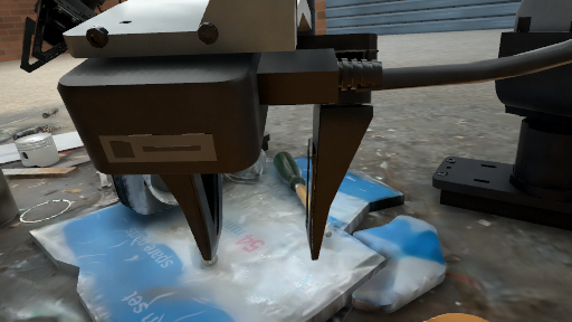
Please give distance of the silver piston seen at 48,154 from the wooden strip seen at 12,174. [cm]
Approx. 6 centimeters.

Please give distance of point 553,168 from the yellow green screwdriver seen at 284,169. [cm]
Approx. 26 centimeters.

Please give distance of point 156,238 from point 524,211. [cm]
Approx. 34 centimeters.

Please give distance of point 220,109 from point 374,268. [cm]
Approx. 24 centimeters.

